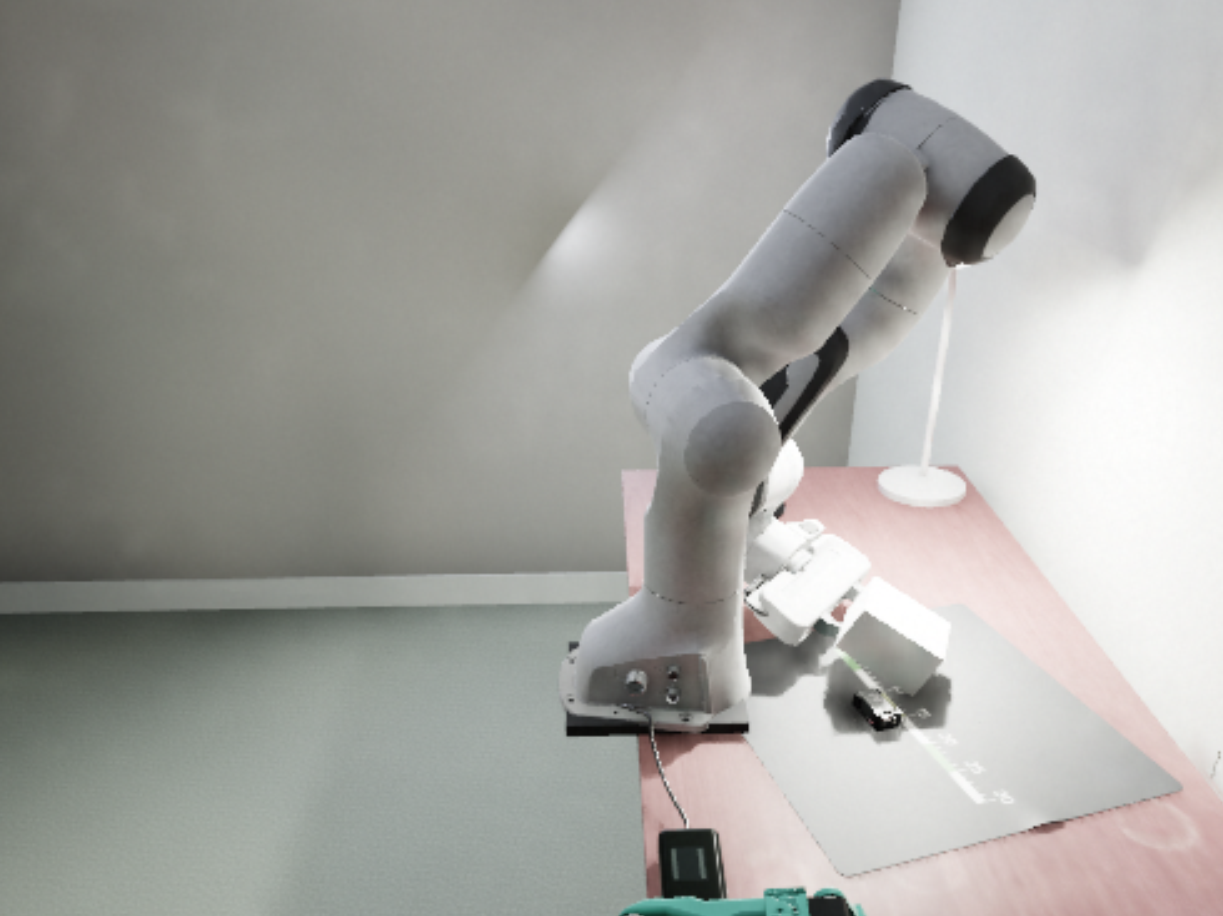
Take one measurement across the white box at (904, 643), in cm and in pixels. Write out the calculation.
True span ≈ 13.0 cm
Edge pixels: (849, 607), (940, 666)
Span in the image = √((940 - 849)² + (666 - 607)²) = 108 px
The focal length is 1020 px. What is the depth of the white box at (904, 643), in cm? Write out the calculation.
Depth = focal length · true span / span in the image = 1020 · 13.0 / 108 = 122.8 cm
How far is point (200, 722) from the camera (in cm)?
239.8
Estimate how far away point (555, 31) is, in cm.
215.4
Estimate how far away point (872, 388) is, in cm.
242.0
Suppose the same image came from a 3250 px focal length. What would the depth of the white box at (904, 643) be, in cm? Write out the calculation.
Depth = focal length · true span / span in the image = 3250 · 13.0 / 108 = 391.2 cm
